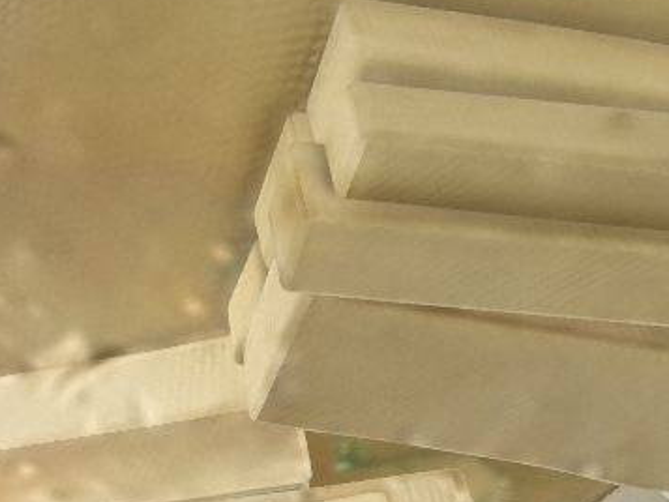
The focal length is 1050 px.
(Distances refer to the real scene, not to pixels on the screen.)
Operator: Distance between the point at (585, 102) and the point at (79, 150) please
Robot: approx. 1.8 in
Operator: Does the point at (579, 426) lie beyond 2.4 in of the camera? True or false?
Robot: true
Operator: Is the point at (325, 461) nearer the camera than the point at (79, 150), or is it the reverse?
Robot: the point at (79, 150)
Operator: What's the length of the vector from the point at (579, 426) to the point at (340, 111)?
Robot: approx. 1.6 in
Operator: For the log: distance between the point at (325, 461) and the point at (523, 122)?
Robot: approx. 2.4 in
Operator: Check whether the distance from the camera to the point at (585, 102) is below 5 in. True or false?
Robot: true
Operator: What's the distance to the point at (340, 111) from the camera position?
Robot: approx. 3.7 in
